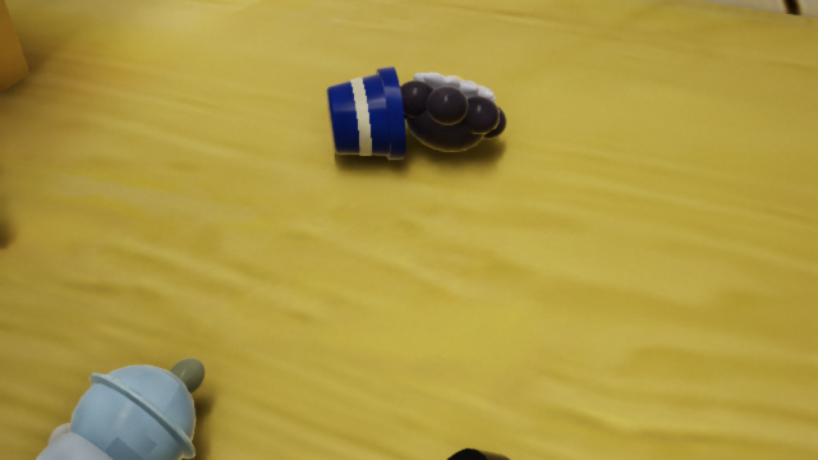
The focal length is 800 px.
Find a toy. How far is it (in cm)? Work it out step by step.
Location: (441, 111)
Edge pixels: (328, 121), (495, 99)
Span in pixels = √((495 − 328)² + (121 − 99)²) = 168 px
True span ≈ 4.3 cm
Depth = focal length × true span / span in pixels = 800 × 4.3 / 168 = 20.5 cm
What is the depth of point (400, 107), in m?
0.200
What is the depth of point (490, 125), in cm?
20.3
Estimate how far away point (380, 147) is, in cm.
20.6
